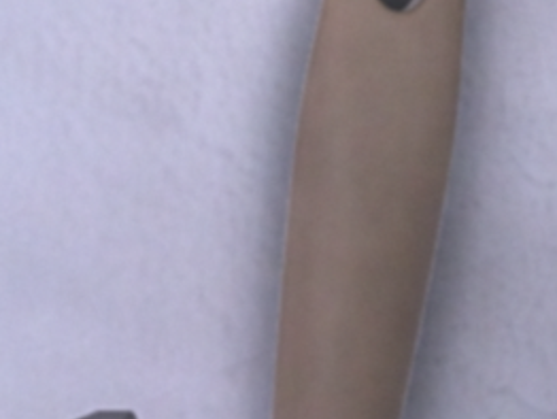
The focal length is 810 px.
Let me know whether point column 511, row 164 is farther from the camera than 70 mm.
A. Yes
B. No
A.
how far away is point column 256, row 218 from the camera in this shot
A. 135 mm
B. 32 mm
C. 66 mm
A.
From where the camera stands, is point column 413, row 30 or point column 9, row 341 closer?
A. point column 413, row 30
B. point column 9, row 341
A.
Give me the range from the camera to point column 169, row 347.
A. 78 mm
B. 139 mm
B.
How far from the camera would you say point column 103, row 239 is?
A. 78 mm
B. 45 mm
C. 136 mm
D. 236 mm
C.
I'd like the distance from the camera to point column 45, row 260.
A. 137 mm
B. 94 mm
A.
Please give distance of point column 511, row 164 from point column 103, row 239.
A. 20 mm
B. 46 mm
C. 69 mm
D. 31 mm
C.
